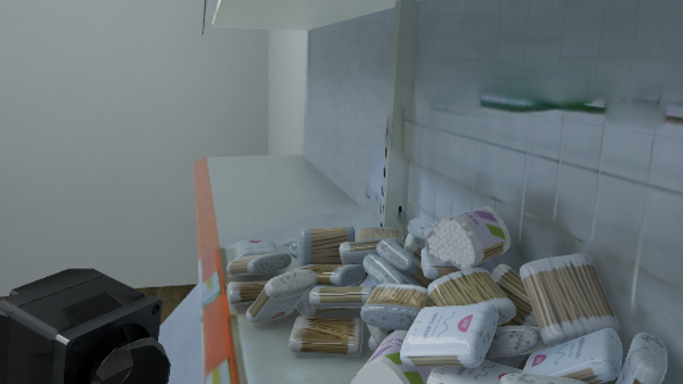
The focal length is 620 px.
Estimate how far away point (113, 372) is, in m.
0.119
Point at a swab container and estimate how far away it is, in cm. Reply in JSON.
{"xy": [497, 237], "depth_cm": 66.6}
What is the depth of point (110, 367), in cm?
12.0
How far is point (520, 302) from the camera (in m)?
0.613
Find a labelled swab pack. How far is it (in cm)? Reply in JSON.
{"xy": [428, 343], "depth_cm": 52.5}
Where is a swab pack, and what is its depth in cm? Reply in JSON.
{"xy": [277, 302], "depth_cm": 68.6}
